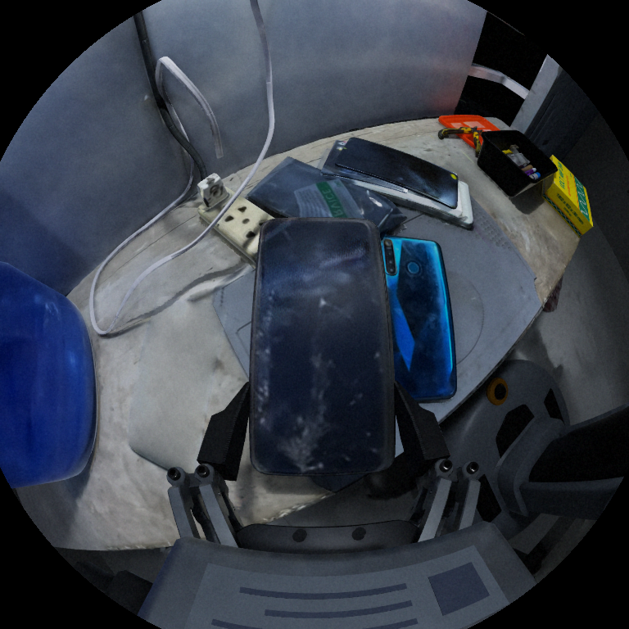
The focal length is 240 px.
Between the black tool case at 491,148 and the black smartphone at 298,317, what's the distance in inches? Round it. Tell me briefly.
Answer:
Estimated: 15 in.
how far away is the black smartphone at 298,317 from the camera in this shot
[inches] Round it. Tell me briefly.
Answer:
Around 6 in.
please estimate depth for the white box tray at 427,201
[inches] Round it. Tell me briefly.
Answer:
That's 9 in.
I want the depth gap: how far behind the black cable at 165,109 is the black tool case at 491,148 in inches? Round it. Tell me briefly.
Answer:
Something like 3 in.
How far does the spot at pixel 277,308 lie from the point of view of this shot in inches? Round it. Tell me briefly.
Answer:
It's roughly 6 in from the lens.
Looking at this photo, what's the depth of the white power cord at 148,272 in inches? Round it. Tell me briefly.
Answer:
About 7 in from the camera.
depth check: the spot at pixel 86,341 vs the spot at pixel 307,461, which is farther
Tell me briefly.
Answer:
Looks like the spot at pixel 86,341.
